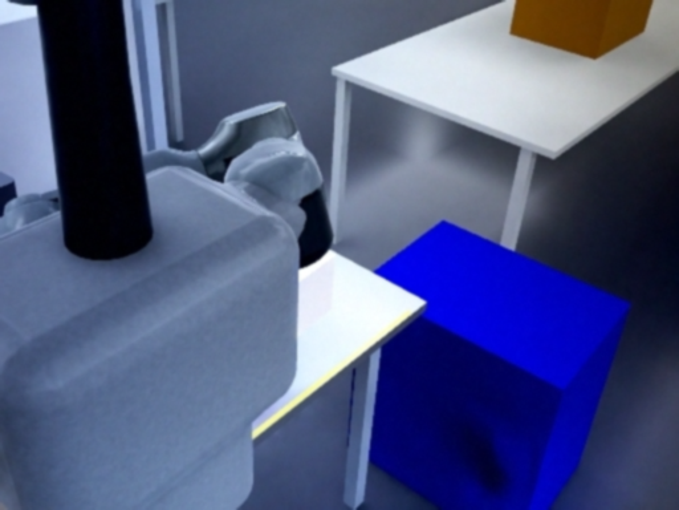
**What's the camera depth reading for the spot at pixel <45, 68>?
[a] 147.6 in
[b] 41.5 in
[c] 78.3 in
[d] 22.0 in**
d

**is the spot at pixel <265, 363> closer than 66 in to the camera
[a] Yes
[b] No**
a

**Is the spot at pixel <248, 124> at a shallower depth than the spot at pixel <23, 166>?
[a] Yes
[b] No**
a

